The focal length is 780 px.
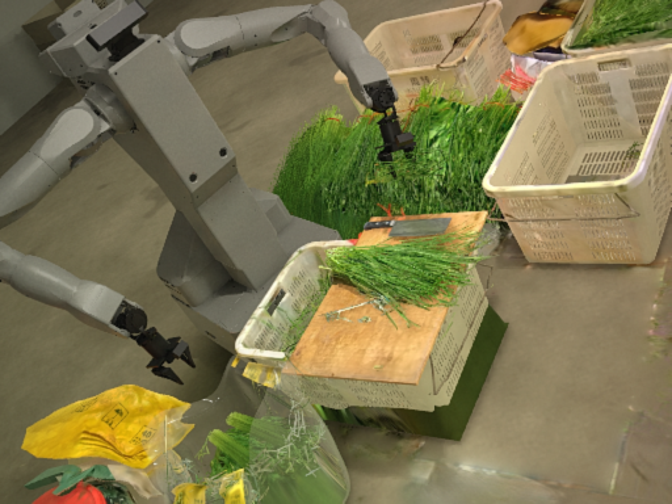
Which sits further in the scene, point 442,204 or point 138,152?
point 442,204

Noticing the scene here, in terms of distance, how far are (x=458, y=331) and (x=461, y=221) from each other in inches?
12.53

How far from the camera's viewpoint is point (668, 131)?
2312mm

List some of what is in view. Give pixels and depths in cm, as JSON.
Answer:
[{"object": "wooden cutting board", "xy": [407, 356], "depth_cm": 190.3}, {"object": "empty white crate", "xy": [521, 166], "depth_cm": 249.7}, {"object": "yellow sack", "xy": [118, 440], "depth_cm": 222.5}]

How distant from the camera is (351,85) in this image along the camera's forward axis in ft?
7.351

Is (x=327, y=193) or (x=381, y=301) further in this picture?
(x=327, y=193)

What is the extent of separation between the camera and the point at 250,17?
2342 millimetres

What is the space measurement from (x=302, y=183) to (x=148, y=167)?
3.072ft

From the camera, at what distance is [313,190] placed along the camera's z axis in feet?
10.387

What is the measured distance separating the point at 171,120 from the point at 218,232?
0.408 meters

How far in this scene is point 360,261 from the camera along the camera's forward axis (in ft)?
7.325

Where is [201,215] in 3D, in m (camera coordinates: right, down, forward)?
(-0.411, -0.110, 2.397)

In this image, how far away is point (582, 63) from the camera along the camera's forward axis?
259.9 cm

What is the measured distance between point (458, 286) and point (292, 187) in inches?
55.61

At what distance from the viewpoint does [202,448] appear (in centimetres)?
224.7

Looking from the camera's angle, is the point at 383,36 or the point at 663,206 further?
the point at 383,36

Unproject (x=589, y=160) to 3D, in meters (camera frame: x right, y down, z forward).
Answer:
(0.885, -0.318, 2.733)

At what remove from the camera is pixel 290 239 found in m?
2.727
